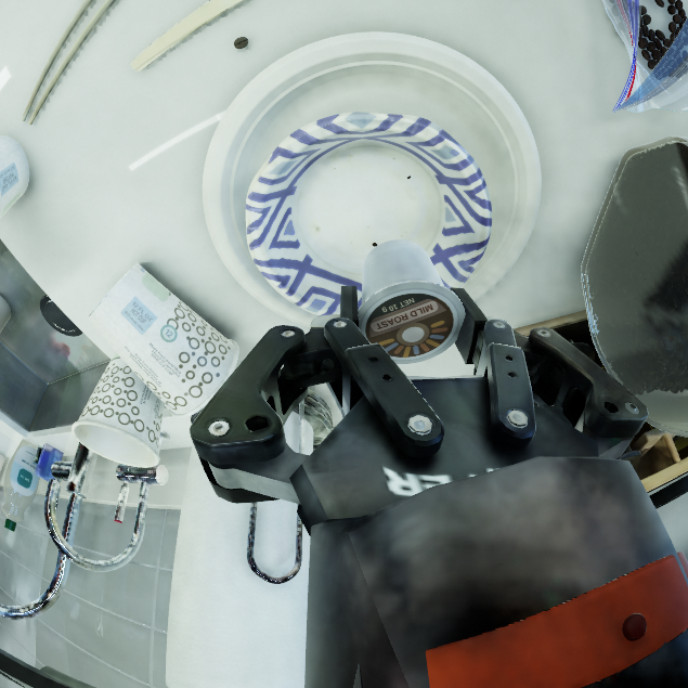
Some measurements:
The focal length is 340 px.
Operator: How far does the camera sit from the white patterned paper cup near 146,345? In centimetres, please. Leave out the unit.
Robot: 22.4
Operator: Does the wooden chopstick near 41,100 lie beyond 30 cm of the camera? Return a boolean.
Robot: false
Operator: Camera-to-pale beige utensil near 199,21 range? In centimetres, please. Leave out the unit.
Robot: 11.7
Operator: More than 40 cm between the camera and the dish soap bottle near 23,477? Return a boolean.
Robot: true
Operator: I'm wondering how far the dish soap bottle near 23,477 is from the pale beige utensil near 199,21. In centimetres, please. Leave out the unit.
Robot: 92.7
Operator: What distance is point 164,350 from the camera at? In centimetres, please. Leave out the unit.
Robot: 23.1
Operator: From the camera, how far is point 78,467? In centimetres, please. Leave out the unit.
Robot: 45.8
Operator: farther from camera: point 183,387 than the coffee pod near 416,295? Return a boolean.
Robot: true
